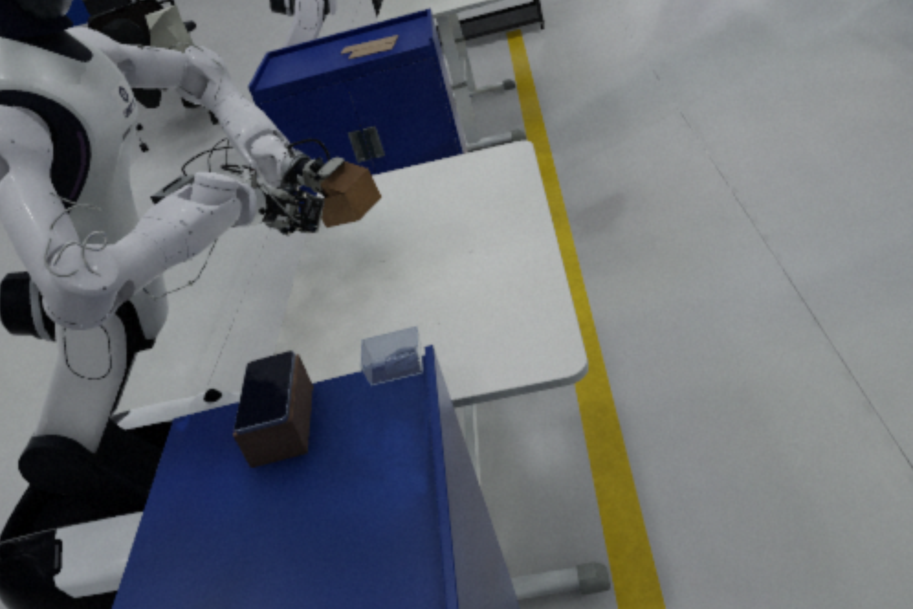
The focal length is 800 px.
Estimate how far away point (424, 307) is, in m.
1.605
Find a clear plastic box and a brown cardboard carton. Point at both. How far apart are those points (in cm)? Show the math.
Clear plastic box: pixel (387, 371), depth ≈ 117.4 cm
Brown cardboard carton: pixel (341, 189), depth ≈ 167.1 cm
Offset across the image ≈ 36.9 cm
Depth offset = 167.1 - 117.4 = 49.7 cm
Total distance = sqrt(offset across the image^2 + depth offset^2) = sqrt(36.9^2 + 49.7^2) = 61.9 cm
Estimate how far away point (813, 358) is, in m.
2.234
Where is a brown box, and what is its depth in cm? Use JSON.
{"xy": [279, 439], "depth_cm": 107.9}
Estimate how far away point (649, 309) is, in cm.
259.9
